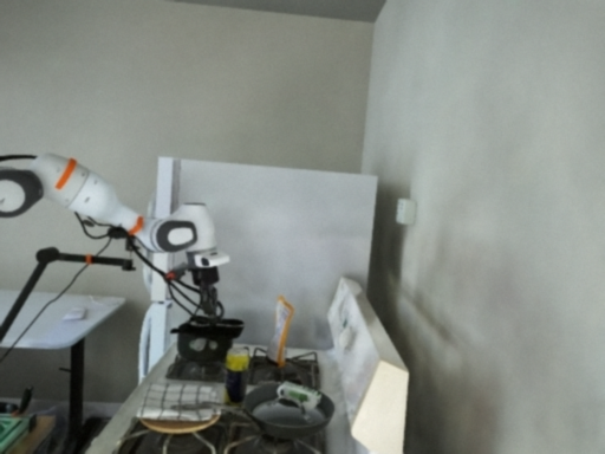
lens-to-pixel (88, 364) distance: 2.81 metres
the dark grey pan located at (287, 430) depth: 0.98 metres
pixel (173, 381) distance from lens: 1.33 metres
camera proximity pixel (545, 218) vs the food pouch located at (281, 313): pixel (545, 218)
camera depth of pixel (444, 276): 1.20 metres
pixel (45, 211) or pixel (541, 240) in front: pixel (541, 240)
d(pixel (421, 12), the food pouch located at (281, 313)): 1.14 metres
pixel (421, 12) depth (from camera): 1.66 metres
